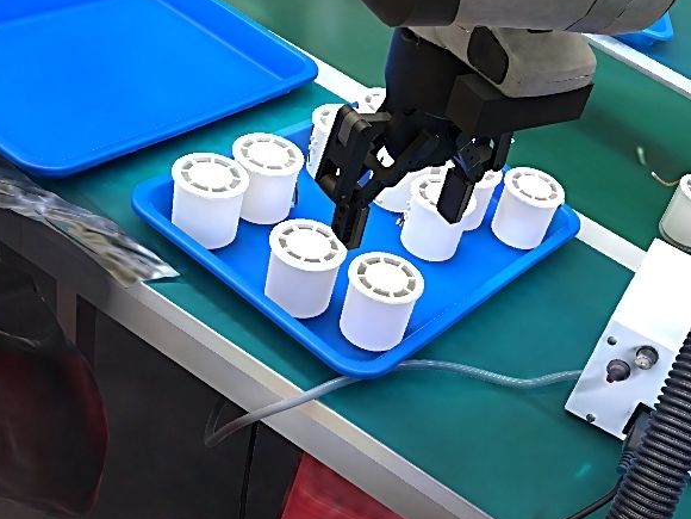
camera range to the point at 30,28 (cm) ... 97.7
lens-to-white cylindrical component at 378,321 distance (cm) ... 70.7
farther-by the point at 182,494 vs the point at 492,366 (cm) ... 73.1
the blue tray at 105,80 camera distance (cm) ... 93.3
